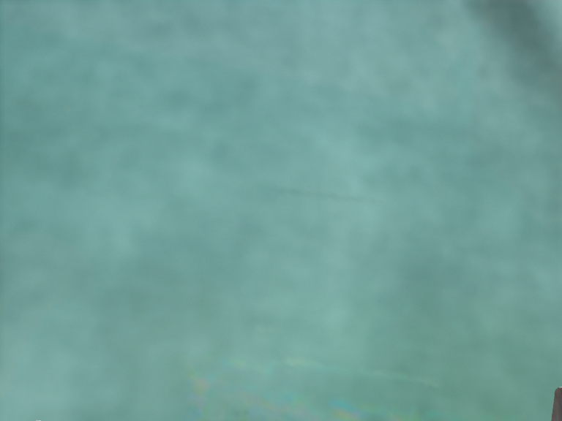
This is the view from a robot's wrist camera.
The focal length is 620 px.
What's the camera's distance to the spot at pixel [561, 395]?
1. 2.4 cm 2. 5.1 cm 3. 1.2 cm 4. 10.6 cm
4. 10.6 cm

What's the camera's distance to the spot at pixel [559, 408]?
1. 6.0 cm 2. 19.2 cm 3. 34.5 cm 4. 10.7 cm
4. 10.7 cm

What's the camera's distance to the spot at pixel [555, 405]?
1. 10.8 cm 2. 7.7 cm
1. 10.8 cm

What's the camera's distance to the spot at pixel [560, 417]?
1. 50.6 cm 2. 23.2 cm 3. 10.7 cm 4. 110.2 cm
3. 10.7 cm

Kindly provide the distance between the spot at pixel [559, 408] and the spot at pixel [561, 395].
0.3 cm

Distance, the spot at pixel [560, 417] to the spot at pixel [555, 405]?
0.2 cm

